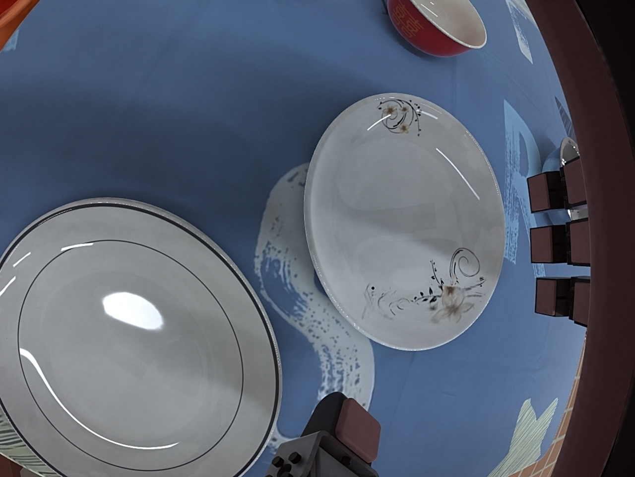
Distance of the point at [119, 421] relative to the white plate located at [435, 219]?
A: 151 mm
B: 426 mm
C: 253 mm
C: 253 mm
The white plate located at [435, 219] is how far from the camera?
A: 215 mm
B: 460 mm
A: 215 mm
Could you estimate how far the point at [25, 314] is from the camera?
A: 101 mm
B: 994 mm
C: 216 mm
D: 464 mm
A: 101 mm
distance camera the point at [578, 300]
A: 577 mm
B: 270 mm
C: 126 mm
C: 126 mm
